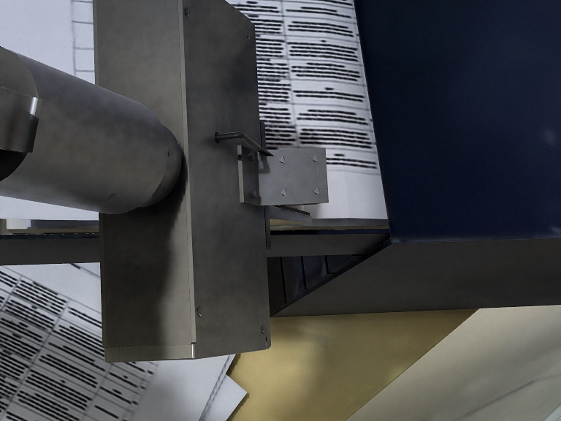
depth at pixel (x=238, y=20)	43.8 centimeters
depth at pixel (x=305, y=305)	76.3 centimeters
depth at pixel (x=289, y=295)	74.7 centimeters
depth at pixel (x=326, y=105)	60.5 centimeters
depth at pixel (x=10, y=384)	70.7 centimeters
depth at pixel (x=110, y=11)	39.2 centimeters
